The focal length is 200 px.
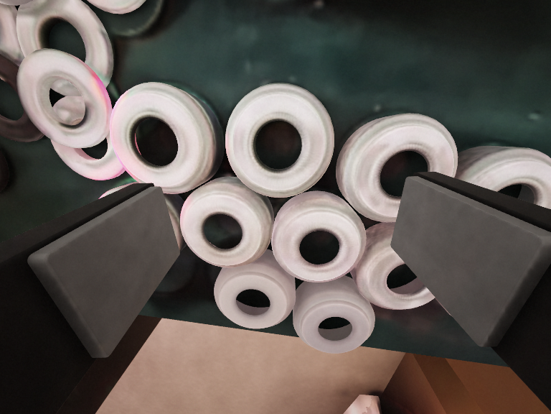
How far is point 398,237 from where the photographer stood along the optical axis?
0.069 m

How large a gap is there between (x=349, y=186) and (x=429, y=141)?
1.89 inches

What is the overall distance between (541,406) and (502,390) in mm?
106

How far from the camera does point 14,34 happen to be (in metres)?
0.128

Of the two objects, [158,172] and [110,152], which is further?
[110,152]

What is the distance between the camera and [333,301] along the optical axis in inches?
6.18

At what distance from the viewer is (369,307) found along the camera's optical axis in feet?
0.528

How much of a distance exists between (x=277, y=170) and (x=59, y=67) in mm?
151

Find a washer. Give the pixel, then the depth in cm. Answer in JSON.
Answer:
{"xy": [62, 65], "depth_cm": 12.6}

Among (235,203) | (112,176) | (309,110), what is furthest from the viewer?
(112,176)

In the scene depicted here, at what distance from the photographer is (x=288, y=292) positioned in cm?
15.9

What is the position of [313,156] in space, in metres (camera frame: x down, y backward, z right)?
(-0.030, -0.119, 0.023)

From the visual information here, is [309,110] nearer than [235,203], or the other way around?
[309,110]

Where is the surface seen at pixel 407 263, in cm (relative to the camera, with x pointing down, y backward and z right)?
(1.8, -6.4, 4.2)

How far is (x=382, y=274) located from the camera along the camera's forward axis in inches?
5.65

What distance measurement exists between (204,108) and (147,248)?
0.105 m

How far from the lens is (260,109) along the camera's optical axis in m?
0.113

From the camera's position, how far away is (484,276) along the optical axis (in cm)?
4.0
